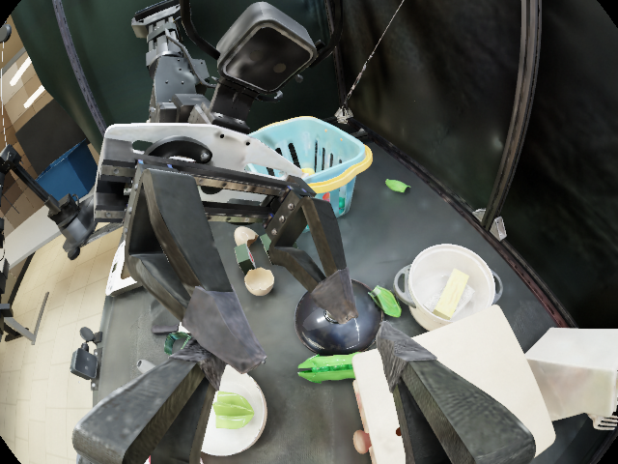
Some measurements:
| greater camera distance (the green toy pea pod at (335, 362), the half egg shell at (256, 282)) | The half egg shell |
| the light blue basket at (298, 131) depth (from camera) | 53.2cm |
| camera depth of the pale yellow rectangular block at (454, 287) | 28.4cm |
| camera depth of the spot at pixel (329, 230) | 15.3cm |
| farther item, the spot at pixel (64, 191) vs the spot at pixel (548, 383) | The spot at pixel (64, 191) |
